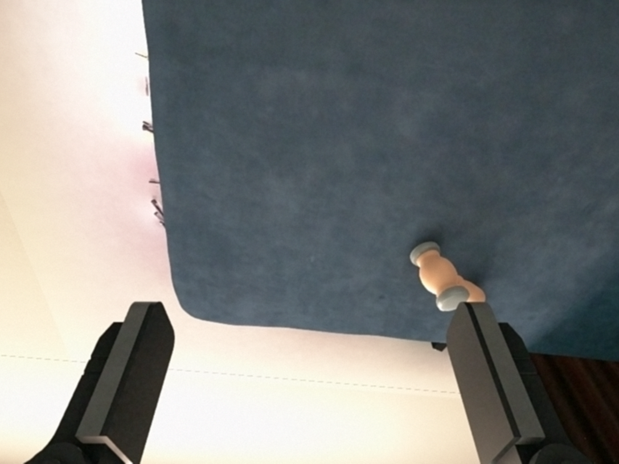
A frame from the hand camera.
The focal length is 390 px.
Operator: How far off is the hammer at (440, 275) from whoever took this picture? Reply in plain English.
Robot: I'd say 38.1 cm.
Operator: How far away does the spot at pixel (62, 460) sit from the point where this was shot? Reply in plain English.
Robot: Looks like 7.7 cm.
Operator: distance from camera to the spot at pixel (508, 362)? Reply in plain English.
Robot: It's about 9.3 cm away.
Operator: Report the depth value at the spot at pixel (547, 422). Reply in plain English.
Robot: 8.6 cm, roughly.
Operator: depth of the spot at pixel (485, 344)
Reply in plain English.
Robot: 9.6 cm from the camera.
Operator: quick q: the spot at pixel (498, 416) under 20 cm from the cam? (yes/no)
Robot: Yes.
